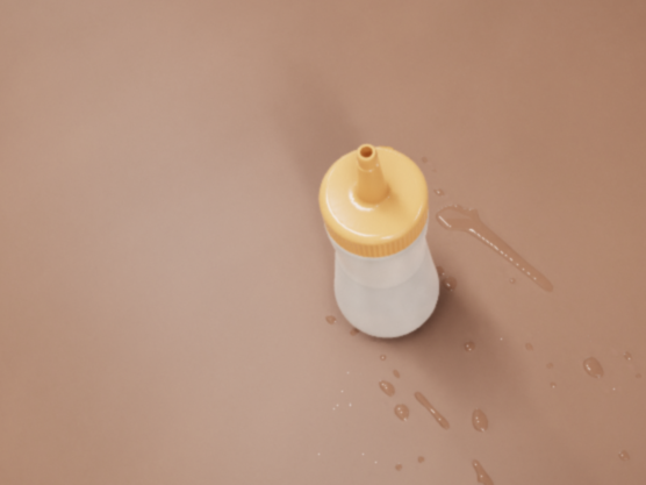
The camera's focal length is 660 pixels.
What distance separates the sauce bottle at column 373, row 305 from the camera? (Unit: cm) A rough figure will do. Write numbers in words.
Forty centimetres.
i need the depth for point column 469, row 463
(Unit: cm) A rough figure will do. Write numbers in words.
Forty-two centimetres.
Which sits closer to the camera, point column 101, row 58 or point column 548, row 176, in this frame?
Point column 548, row 176.
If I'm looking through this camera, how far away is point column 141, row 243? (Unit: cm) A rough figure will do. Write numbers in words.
Fifty centimetres.
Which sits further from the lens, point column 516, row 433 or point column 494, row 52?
Point column 494, row 52.
